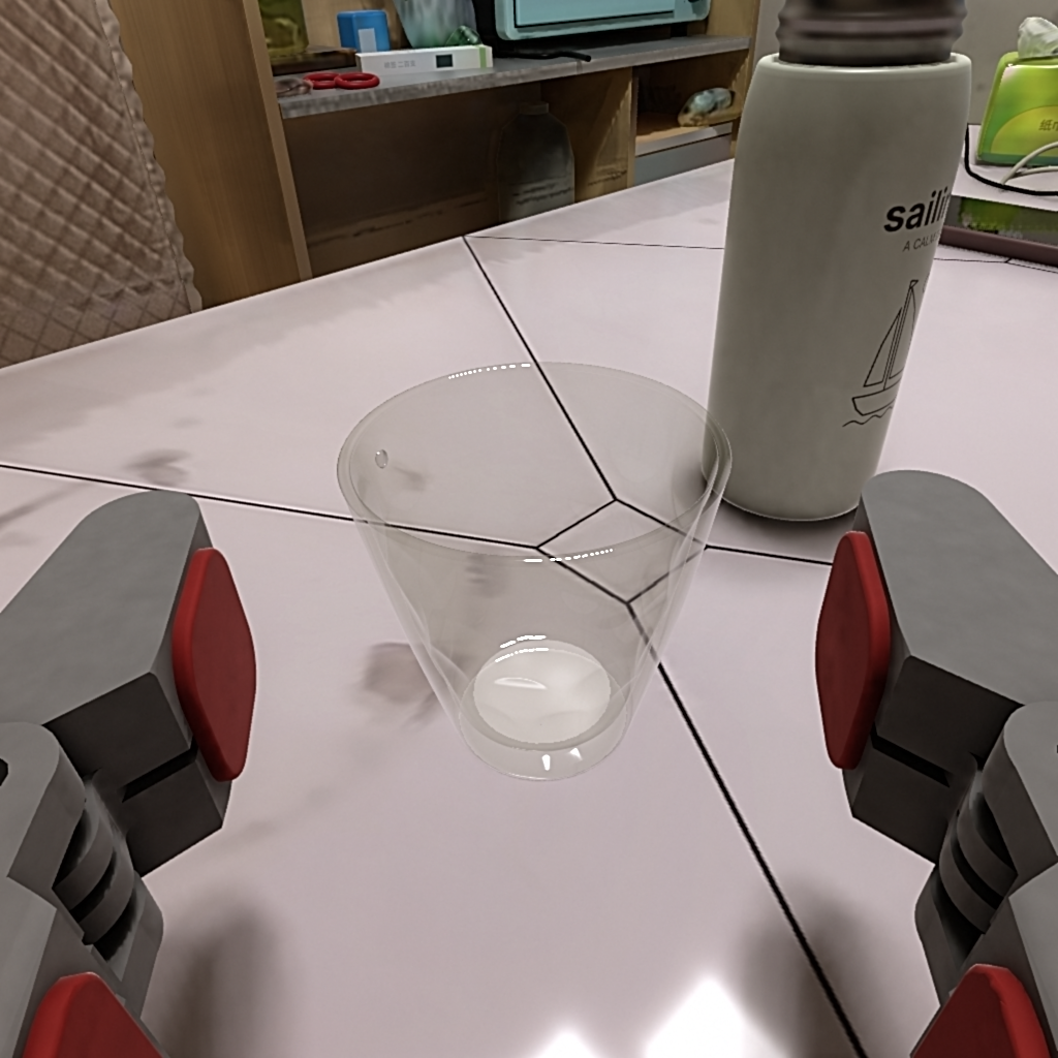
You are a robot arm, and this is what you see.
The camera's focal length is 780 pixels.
(1) need width of the clear cup
(Unit: cm)
Solution: About 7.4 cm.
(2) depth of the tissue at (1031, 41)
(Unit: cm)
Solution: About 69.4 cm.
(3) I'd like to know which is nearer the camera: the clear cup or the insulated bottle at (826, 212).
Solution: The clear cup.
